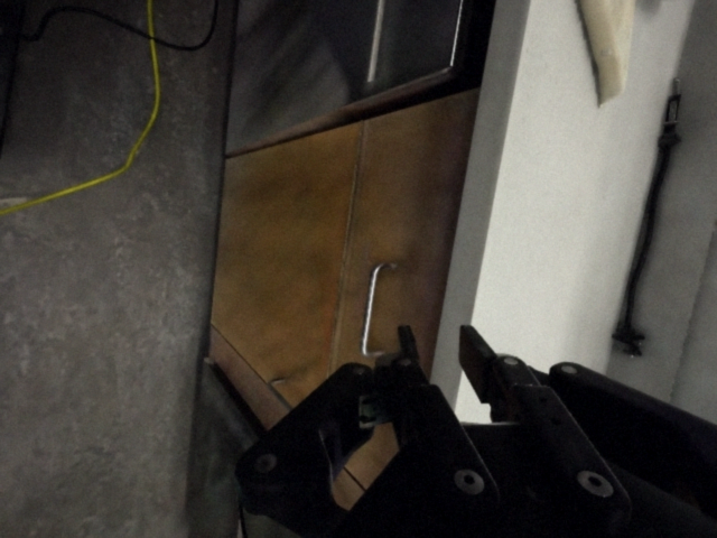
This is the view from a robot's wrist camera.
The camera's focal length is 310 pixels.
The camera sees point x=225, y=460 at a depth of 68 cm.
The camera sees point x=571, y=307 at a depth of 44 cm.
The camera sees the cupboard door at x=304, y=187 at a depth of 52 cm.
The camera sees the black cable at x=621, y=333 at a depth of 64 cm.
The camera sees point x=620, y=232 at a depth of 54 cm.
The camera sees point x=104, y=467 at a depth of 86 cm.
